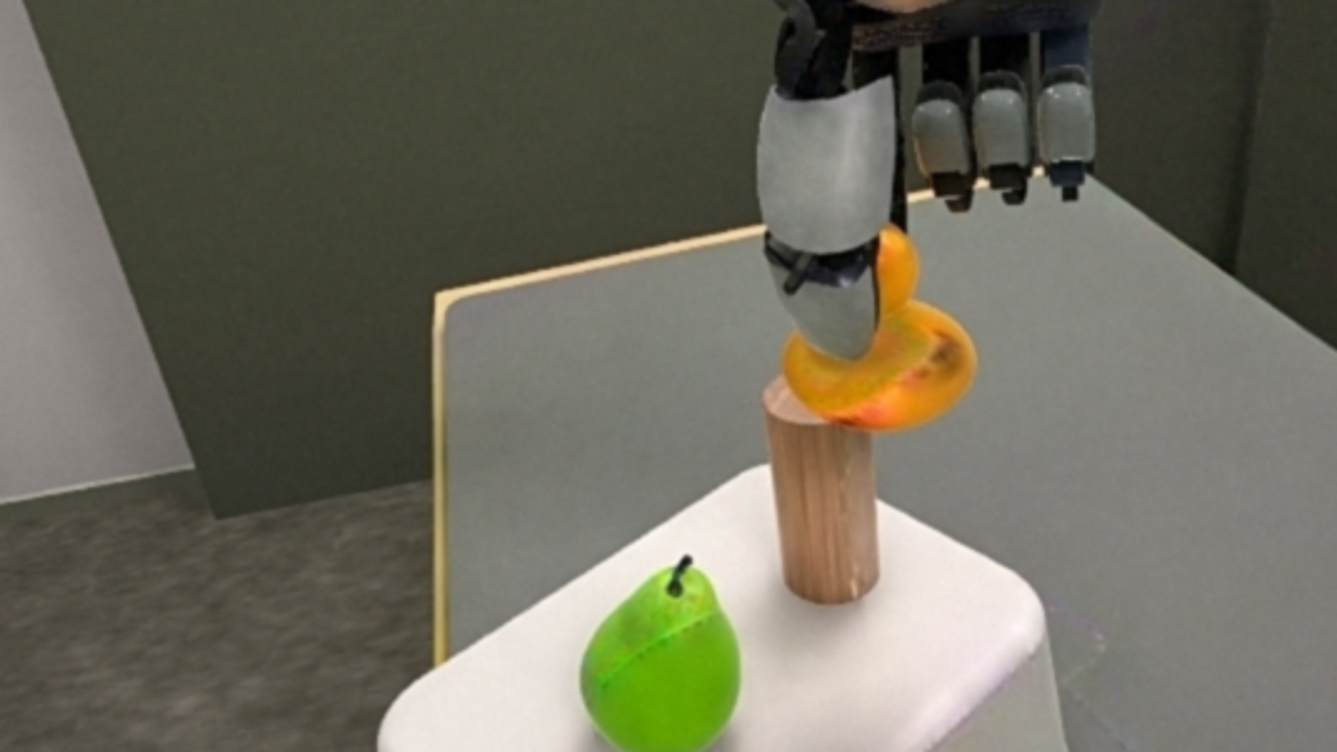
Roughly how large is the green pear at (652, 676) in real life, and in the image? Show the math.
Physical size ≈ 6.4 cm
Endpoints: (588, 714), (734, 629)
Size in the image = √((734 − 588)² + (714 − 629)²) = 169 px
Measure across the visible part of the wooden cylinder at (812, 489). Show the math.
Physical size ≈ 4.4 cm
Endpoints: (772, 494), (874, 482)
Size in the image = √((874 − 772)² + (494 − 482)²) = 103 px
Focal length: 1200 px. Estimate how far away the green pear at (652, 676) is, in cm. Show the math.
Distance = focal length × physical size ÷ size in the image = 1200 × 6.4 ÷ 169 = 45.4 cm
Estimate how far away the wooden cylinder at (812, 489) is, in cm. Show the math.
Distance = focal length × physical size ÷ size in the image = 1200 × 4.4 ÷ 103 = 51.3 cm
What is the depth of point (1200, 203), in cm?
214.7
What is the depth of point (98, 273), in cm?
205.1
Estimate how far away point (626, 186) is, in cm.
198.1
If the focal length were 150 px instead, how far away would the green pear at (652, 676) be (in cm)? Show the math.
Distance = focal length × physical size ÷ size in the image = 150 × 6.4 ÷ 169 = 5.7 cm
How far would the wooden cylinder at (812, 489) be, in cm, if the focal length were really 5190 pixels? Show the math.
Distance = focal length × physical size ÷ size in the image = 5190 × 4.4 ÷ 103 = 221.7 cm
